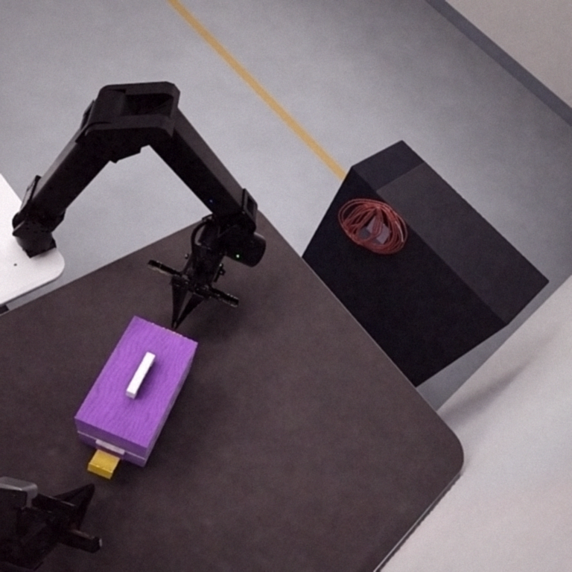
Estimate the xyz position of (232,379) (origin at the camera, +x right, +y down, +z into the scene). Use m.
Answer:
(-0.097, 0.171, 0.932)

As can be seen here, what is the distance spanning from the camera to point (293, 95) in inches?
101.15

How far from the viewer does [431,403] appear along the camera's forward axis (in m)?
1.90

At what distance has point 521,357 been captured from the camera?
1562mm

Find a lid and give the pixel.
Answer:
(138, 379)

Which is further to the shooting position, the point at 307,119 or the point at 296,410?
the point at 307,119

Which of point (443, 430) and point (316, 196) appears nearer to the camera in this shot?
point (443, 430)

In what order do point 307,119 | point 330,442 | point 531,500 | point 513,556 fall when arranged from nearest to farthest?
point 513,556 → point 531,500 → point 330,442 → point 307,119

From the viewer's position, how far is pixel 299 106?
2537mm

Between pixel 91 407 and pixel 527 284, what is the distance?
1035 millimetres

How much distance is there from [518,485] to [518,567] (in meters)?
0.21

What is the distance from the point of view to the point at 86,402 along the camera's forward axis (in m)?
0.71

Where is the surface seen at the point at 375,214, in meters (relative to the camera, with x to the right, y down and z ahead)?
(0.231, -0.185, 1.308)

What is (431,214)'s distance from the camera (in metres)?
1.28

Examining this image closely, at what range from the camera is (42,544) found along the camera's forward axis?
62.3 centimetres

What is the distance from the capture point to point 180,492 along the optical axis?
813mm

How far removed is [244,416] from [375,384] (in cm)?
27.4

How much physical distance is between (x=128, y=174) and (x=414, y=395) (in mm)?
1502
